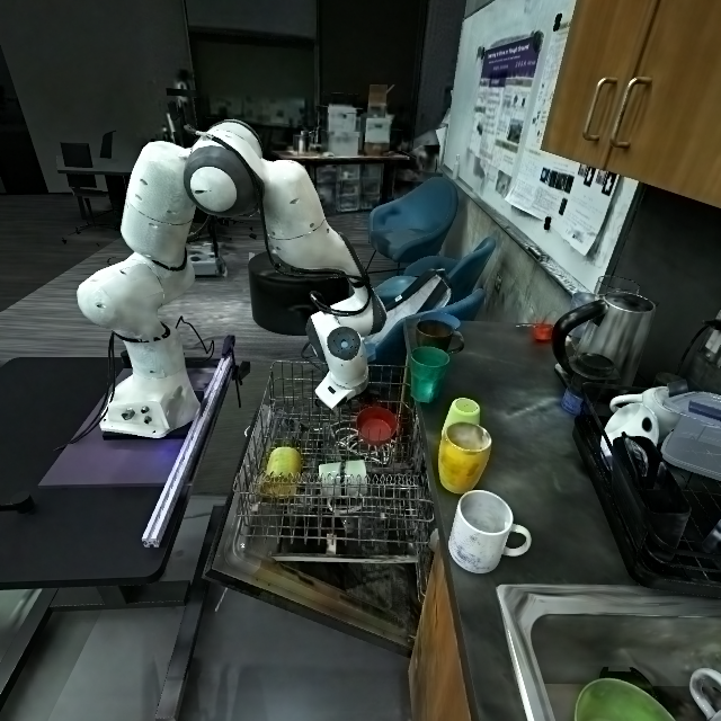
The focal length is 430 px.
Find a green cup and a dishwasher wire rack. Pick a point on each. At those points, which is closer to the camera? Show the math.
Green cup: at (434, 361), depth: about 103.0 cm
Dishwasher wire rack: at (404, 465), depth: about 118.0 cm
Compare the depths: 103.0 < 118.0
Closer: green cup
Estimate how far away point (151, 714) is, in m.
1.181
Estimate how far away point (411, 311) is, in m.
2.040
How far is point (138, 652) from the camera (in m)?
1.307
